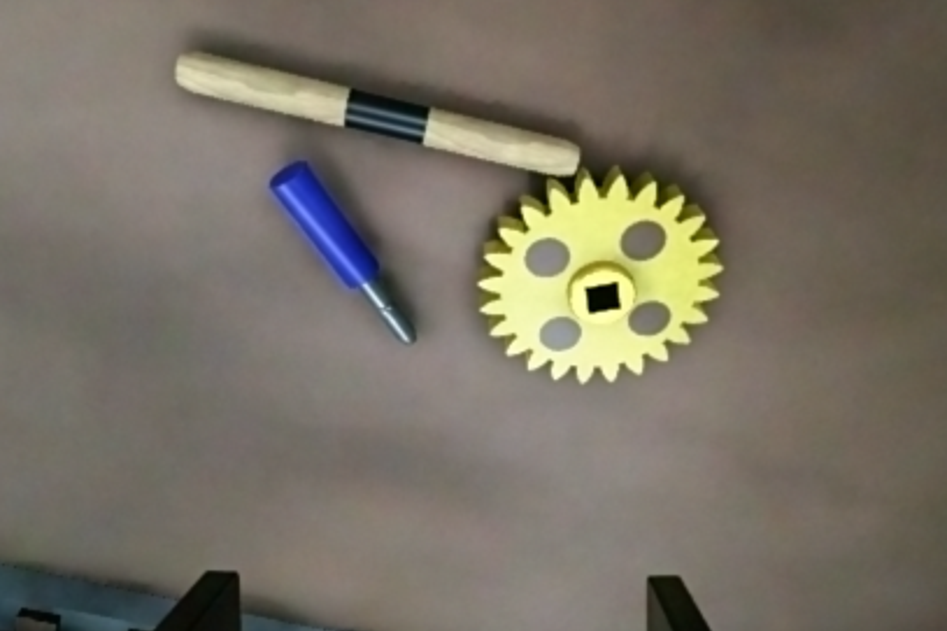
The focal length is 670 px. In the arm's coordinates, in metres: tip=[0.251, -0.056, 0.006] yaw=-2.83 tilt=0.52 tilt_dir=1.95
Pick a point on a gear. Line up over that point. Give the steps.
Gear: pixel (566, 294)
Where the gripper would land: (455, 344)
Error right in the picture ≈ 0.035 m
Error up in the picture ≈ 0.029 m
Picture right, in the arm's axes = (cos(yaw), sin(yaw)) = (cos(-2.83), sin(-2.83)) = (-0.952, -0.307)
Picture up, in the arm's axes = (-sin(yaw), cos(yaw)) = (0.307, -0.952)
Move = error right × picture right + error up × picture up = 0.035 × (-0.952, -0.307) + 0.029 × (0.307, -0.952) = (-0.024, -0.038) m
Target = tip + move = (0.251, -0.056) + (-0.024, -0.038) = (0.227, -0.094) m
Length of the move = √((-0.024)² + (-0.038)²) = 0.045 m
Lined up before moving (within 0.02 m)? 0.045 ≥ 0.02, so no
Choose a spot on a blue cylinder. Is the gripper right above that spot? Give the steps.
Blue cylinder: pixel (329, 229)
Where the gripper would land: (455, 344)
Error right in the picture ≈ -0.034 m
Error up in the picture ≈ 0.053 m
Picture right, in the arm's axes = (cos(yaw), sin(yaw)) = (cos(-2.83), sin(-2.83)) = (-0.952, -0.307)
Picture up, in the arm's axes = (-sin(yaw), cos(yaw)) = (0.307, -0.952)
Move = error right × picture right + error up × picture up = -0.034 × (-0.952, -0.307) + 0.053 × (0.307, -0.952) = (0.049, -0.040) m
Target = tip + move = (0.251, -0.056) + (0.049, -0.040) = (0.300, -0.096) m
Length of the move = √(0.049² + (-0.040)²) = 0.063 m
Lined up (within 0.02 m)? 0.063 ≥ 0.02, so no
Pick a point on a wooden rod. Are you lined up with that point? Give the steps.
Wooden rod: pixel (464, 129)
Where the gripper would land: (455, 344)
Error right in the picture ≈ 0.005 m
Error up in the picture ≈ 0.081 m
Picture right, in the arm's axes = (cos(yaw), sin(yaw)) = (cos(-2.83), sin(-2.83)) = (-0.952, -0.307)
Picture up, in the arm's axes = (-sin(yaw), cos(yaw)) = (0.307, -0.952)
Move = error right × picture right + error up × picture up = 0.005 × (-0.952, -0.307) + 0.081 × (0.307, -0.952) = (0.020, -0.079) m
Target = tip + move = (0.251, -0.056) + (0.020, -0.079) = (0.271, -0.135) m
Length of the move = √(0.020² + (-0.079)²) = 0.081 m
Lined up (within 0.02 m)? 0.081 ≥ 0.02, so no
